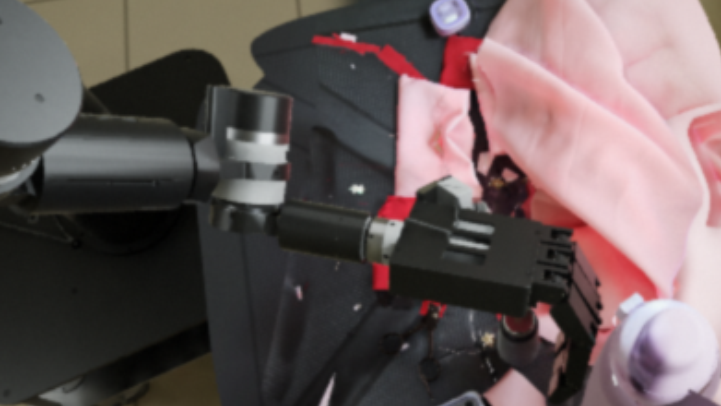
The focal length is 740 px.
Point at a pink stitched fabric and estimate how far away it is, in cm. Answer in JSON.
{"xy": [443, 115], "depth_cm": 99.2}
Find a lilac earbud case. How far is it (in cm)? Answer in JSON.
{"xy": [458, 19], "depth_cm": 103.8}
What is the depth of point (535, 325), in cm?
80.5
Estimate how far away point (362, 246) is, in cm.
71.8
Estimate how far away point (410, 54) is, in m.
1.059
